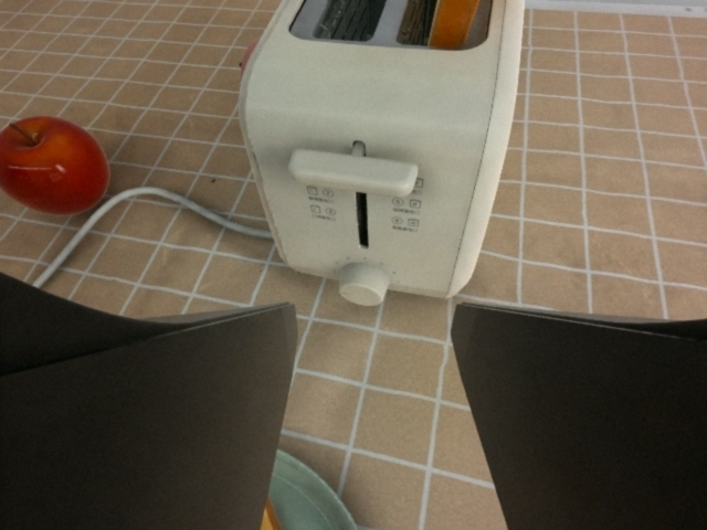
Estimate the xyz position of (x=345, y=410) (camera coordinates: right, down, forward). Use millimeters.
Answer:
(-5, 93, 263)

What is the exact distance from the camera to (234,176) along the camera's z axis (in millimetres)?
376

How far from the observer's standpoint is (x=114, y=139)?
16.32 inches

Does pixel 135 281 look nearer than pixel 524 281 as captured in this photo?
No

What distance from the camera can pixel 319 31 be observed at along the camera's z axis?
0.219m

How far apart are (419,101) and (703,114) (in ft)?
1.194

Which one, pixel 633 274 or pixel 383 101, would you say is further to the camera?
pixel 633 274

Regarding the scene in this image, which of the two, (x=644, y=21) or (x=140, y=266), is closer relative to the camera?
(x=140, y=266)

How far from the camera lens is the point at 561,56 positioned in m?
0.430

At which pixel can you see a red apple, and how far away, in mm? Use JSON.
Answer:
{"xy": [70, 177], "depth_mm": 323}

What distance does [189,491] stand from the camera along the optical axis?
45 mm

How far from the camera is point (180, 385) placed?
0.136ft

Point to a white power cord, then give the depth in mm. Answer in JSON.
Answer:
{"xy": [199, 210], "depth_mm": 341}

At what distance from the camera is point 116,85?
45.9 cm

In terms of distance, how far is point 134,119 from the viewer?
42.8 cm

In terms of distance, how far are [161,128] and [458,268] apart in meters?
0.344

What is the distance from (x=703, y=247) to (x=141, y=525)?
38.7 cm

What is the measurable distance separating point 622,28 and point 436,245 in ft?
1.373

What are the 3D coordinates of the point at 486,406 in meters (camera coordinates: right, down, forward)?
(0.027, 0.029, 0.085)
